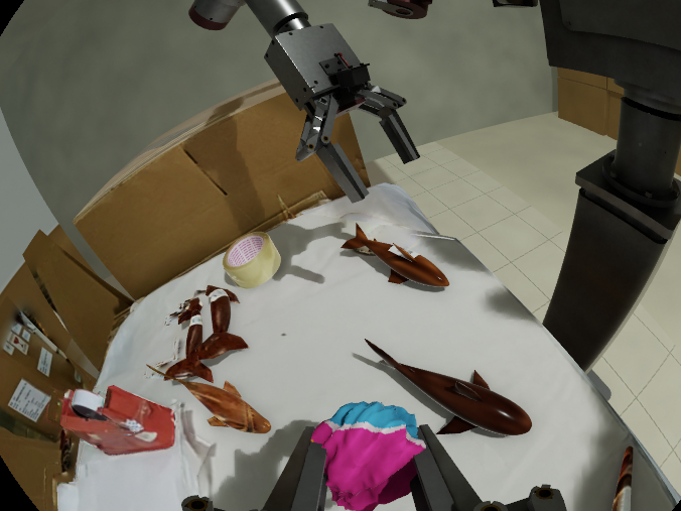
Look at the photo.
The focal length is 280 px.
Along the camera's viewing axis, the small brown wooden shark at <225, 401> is 28.8 cm out.
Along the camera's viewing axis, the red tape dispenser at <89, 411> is 26.6 cm out.
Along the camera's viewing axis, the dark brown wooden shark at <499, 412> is 19.6 cm out.
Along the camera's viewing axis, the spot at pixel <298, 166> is 59.6 cm out.
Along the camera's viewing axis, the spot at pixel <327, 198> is 65.9 cm out.
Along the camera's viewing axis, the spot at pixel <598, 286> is 31.7 cm out.
